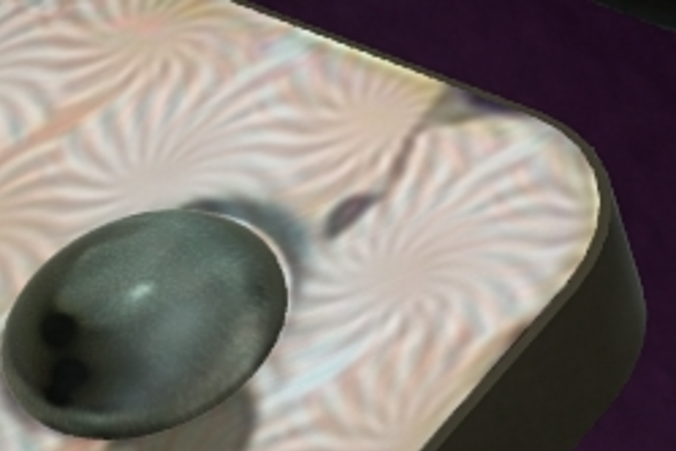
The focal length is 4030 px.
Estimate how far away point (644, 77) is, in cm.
65.1
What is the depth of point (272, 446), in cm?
40.3
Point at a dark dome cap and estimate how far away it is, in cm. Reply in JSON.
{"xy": [161, 281], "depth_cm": 41.3}
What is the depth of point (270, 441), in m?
0.403
